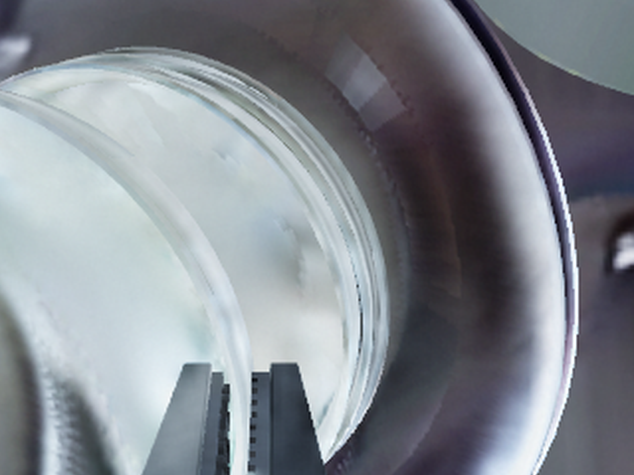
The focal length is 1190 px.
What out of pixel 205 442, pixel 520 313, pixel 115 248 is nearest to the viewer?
pixel 205 442

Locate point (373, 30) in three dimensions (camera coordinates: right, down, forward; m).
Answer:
(0.011, -0.042, 0.242)

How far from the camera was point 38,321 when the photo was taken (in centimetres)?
23.0

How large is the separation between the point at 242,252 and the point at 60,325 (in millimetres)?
60

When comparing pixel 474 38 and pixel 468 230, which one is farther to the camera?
pixel 468 230

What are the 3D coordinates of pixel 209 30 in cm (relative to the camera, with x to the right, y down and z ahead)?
(-2.5, -4.8, 27.5)

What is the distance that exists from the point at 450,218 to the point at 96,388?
0.08 m

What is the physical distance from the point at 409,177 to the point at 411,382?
0.05 meters

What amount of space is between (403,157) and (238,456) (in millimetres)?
89

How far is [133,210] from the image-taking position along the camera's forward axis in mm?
206

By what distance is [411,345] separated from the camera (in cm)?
27.4

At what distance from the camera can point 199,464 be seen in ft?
0.55

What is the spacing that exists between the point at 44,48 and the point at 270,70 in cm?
6.1

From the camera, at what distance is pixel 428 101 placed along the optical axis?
0.793 ft

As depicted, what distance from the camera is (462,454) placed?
0.26 m

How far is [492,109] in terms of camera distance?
23.0 centimetres

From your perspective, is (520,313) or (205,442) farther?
(520,313)

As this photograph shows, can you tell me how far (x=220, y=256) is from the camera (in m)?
0.28

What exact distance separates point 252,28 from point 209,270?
0.307ft

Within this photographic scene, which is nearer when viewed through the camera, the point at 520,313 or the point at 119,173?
the point at 119,173

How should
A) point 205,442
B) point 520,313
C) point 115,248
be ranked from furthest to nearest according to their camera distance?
point 520,313, point 115,248, point 205,442

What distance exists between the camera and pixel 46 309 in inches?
9.00

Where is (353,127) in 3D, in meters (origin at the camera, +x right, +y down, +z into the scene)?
(0.008, -0.025, 0.266)
